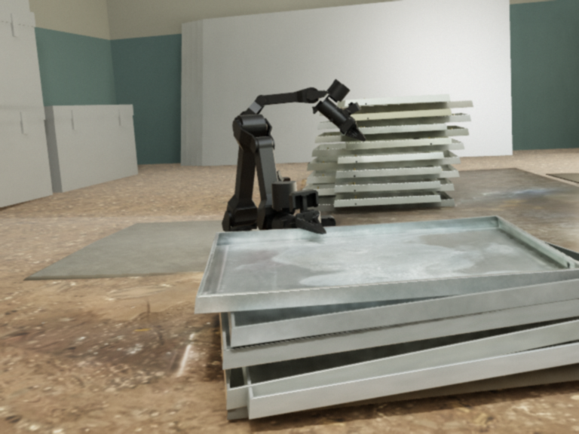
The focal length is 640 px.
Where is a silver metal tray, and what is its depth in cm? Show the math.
Pixel: (457, 258)
Edge pixels: (203, 273), (557, 249)
Apparent span = √((557 − 203)² + (273 − 249)²) = 355 px
True span ≈ 63.2 cm
Depth = focal length × true span / apparent span = 640 × 63.2 / 355 = 113.9 cm
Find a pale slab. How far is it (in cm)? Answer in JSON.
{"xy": [359, 117], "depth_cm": 250.5}
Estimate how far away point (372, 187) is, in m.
2.48
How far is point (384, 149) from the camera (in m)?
2.57
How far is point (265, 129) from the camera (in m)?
1.59
